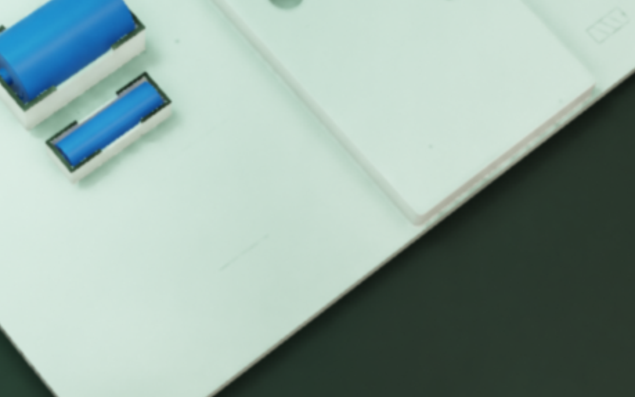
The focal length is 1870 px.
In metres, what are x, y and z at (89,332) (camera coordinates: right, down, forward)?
(-0.095, 0.056, 0.778)

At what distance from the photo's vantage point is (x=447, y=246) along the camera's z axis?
2.678 feet

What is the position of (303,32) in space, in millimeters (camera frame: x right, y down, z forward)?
(-6, -73, 826)

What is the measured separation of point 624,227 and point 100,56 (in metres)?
0.241

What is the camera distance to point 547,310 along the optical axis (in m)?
0.809

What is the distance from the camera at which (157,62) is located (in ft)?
2.719

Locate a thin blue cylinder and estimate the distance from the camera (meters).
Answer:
(97, 127), 0.798 meters

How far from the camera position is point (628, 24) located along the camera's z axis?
2.816 feet

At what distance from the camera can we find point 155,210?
80.2 cm

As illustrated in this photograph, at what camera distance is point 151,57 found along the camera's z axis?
83.0cm

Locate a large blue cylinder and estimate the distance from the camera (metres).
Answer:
[54,32], 0.793 metres

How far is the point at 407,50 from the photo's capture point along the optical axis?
827 mm

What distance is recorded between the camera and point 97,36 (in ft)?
2.628
